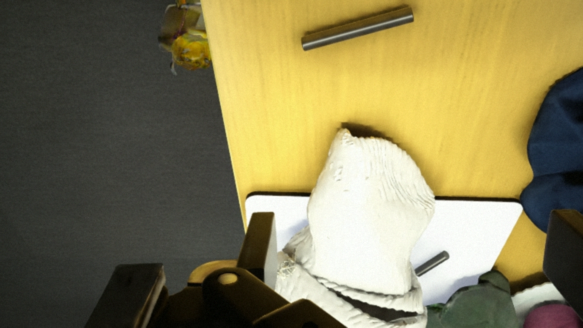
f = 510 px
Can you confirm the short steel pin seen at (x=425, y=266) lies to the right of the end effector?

yes

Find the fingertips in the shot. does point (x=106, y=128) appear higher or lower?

higher

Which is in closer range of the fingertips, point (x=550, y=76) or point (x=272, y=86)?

point (x=272, y=86)

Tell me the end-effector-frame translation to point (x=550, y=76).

0.104 m to the right; 0.028 m up; 0.139 m forward

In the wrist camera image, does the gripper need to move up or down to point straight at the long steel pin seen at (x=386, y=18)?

up

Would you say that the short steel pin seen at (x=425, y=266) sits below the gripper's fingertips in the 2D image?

yes

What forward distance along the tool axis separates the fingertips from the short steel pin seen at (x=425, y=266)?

0.212 m

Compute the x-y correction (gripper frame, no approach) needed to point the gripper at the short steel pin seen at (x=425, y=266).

0.062 m to the right; 0.137 m down

